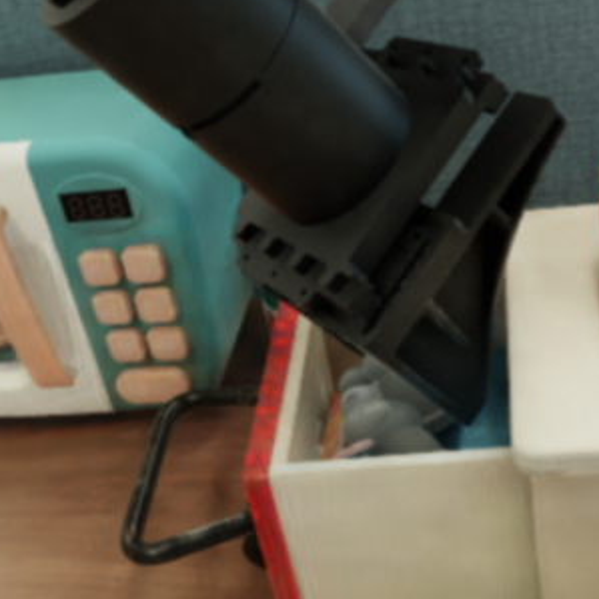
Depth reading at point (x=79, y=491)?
47 cm
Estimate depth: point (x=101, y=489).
47 cm
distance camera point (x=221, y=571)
41 cm
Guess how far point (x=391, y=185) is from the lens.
31 cm
